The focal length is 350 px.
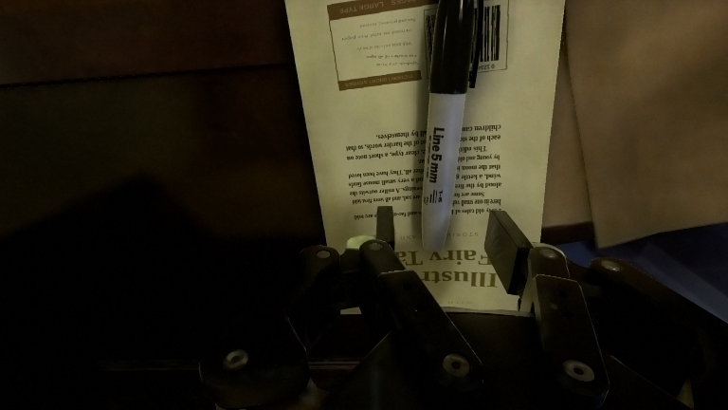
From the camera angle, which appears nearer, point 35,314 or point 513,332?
point 513,332

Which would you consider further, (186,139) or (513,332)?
(186,139)

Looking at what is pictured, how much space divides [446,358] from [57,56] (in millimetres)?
268

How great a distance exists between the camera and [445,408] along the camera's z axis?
7.2cm

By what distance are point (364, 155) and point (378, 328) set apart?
4.33 inches

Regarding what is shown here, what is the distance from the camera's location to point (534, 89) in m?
0.17

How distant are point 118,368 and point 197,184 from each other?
0.19 metres

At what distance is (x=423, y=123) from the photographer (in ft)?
0.61

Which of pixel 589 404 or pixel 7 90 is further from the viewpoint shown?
pixel 7 90

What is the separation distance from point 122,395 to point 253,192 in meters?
0.23

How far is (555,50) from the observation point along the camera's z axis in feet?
0.53

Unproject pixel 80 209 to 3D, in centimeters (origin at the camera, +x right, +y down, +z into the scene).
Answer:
(-19.8, 0.3, 24.5)

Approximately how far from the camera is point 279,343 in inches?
3.29

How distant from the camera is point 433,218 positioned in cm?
19.1

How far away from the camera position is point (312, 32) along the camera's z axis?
0.17m

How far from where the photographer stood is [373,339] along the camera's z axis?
0.380ft

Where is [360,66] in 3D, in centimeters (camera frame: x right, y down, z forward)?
(-0.2, -7.0, 17.8)

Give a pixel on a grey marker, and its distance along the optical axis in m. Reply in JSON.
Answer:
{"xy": [434, 190], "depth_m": 0.184}
